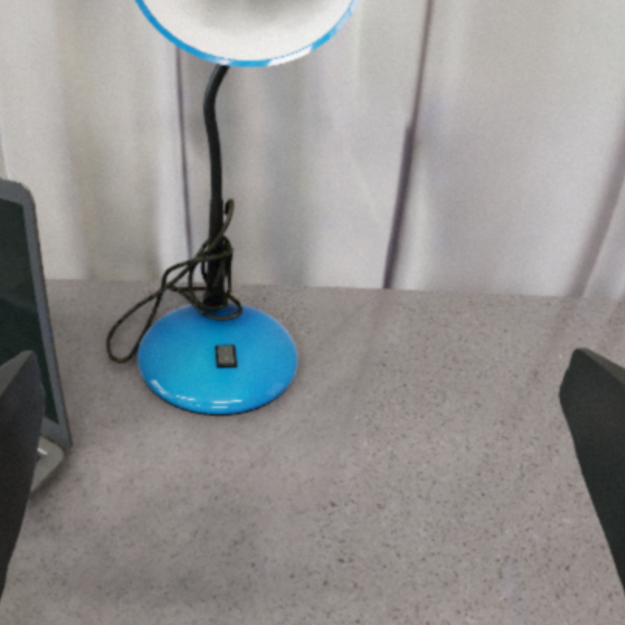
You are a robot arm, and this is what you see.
The distance from the camera to the spot at x=507, y=326 minus the distance to the spot at x=158, y=385 comes out to 5.8 in.
Seen from the camera, the spot at x=405, y=304 lies at a depth of 23.6 in.
Of the spot at x=587, y=402 and the spot at x=213, y=538, nearest the camera position is the spot at x=587, y=402.
Measured from the camera, the spot at x=228, y=557 is 13.4 in away.
Along the camera's viewing axis, the spot at x=501, y=337 is 22.6 in out.
